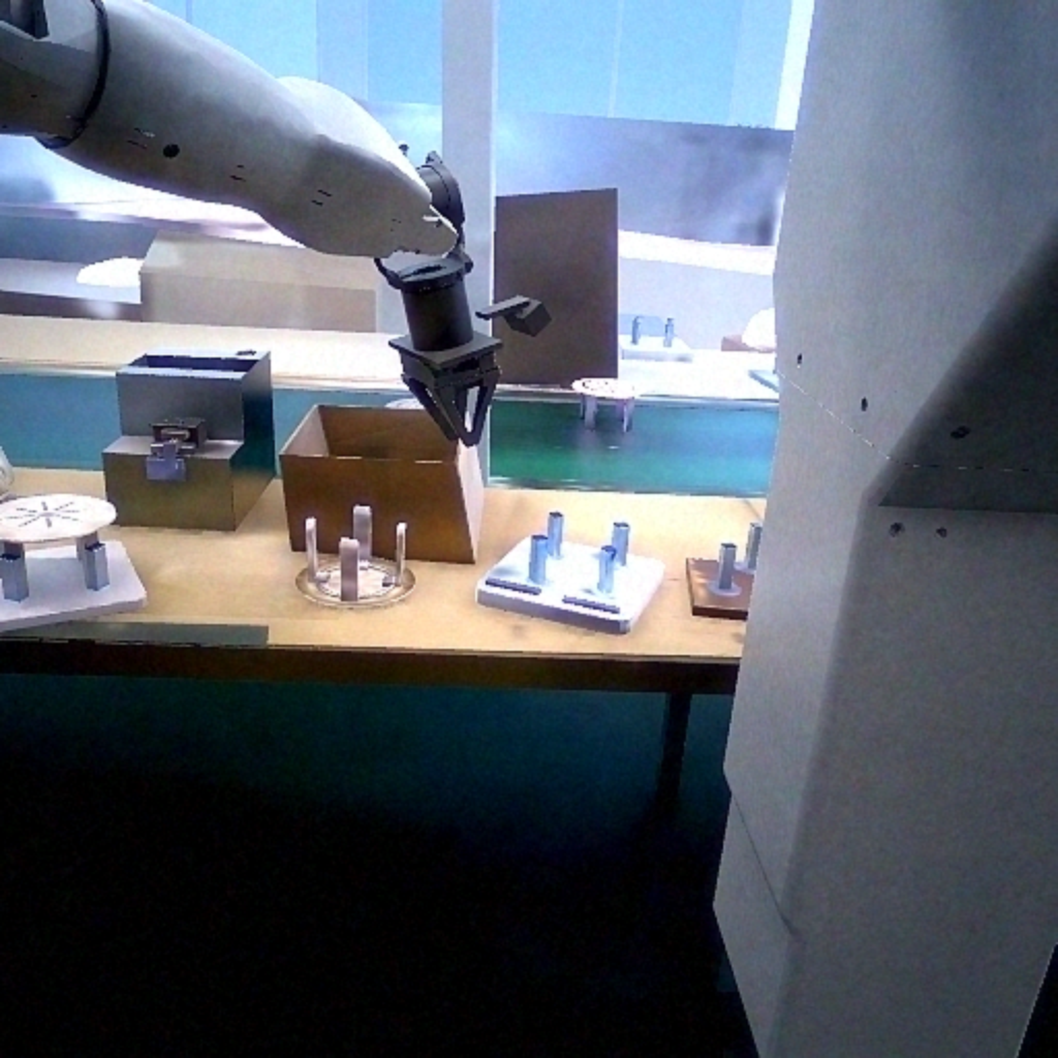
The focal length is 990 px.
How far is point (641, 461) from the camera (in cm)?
133.5
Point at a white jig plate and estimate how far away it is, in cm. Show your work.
Pixel: (577, 577)
Edges: (508, 553), (656, 587)
Size in pixels = √((656 - 508)² + (587 - 553)²) = 152 px
Actual size ≈ 14.8 cm
Depth = focal length · actual size / size in pixels = 990 · 14.8 / 152 = 96.4 cm
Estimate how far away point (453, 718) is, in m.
2.14
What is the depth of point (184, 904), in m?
1.59
